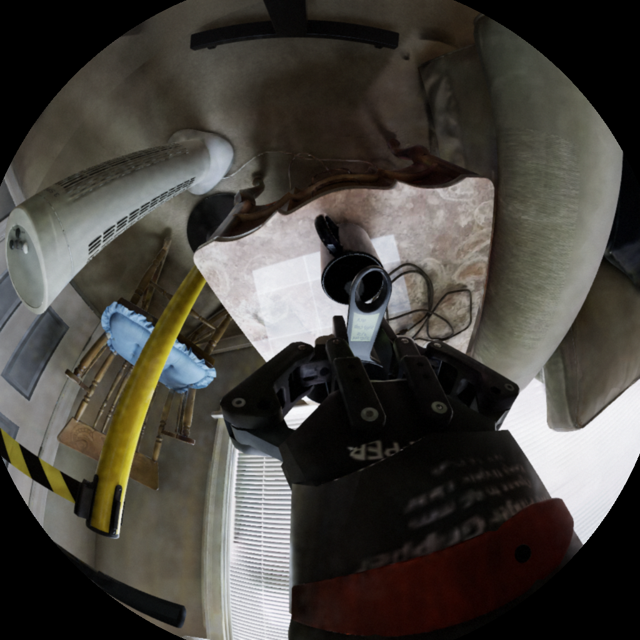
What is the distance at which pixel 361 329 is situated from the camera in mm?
152

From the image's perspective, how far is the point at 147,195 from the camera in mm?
361

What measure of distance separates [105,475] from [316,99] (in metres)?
1.085

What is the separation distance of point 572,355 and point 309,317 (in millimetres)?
614

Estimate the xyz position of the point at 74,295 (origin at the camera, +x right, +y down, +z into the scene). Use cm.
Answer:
(-157.9, -15.9, 94.5)

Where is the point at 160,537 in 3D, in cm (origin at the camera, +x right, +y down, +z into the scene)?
(-70.2, 95.9, 56.6)

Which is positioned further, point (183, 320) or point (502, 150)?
point (183, 320)

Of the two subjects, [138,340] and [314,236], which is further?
[138,340]

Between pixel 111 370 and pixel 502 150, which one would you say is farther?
pixel 111 370

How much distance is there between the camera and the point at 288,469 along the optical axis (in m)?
0.063

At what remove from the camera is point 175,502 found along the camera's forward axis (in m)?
0.694

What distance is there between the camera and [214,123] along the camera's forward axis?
1.869ft

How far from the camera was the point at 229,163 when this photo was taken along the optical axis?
67.1 cm

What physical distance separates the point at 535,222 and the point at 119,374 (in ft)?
4.592

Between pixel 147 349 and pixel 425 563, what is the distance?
0.554 m

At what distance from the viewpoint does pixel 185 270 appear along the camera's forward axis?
39.42 inches

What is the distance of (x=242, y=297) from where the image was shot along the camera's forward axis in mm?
432
